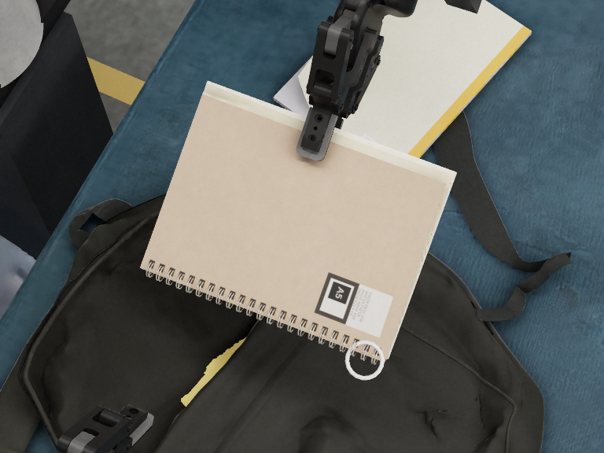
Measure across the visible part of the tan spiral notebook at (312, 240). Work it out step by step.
True span ≈ 20.7 cm
Edge pixels: (169, 187), (417, 279)
Span in the image = √((417 − 169)² + (279 − 187)²) = 265 px
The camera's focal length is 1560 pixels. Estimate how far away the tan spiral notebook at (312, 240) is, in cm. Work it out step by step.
Distance = focal length × true span ÷ span in the image = 1560 × 20.7 ÷ 265 = 121.9 cm
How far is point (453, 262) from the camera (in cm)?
140.3
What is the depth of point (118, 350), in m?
1.318
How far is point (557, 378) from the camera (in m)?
1.354
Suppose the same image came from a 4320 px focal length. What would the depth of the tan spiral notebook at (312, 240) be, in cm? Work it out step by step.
Distance = focal length × true span ÷ span in the image = 4320 × 20.7 ÷ 265 = 337.4 cm
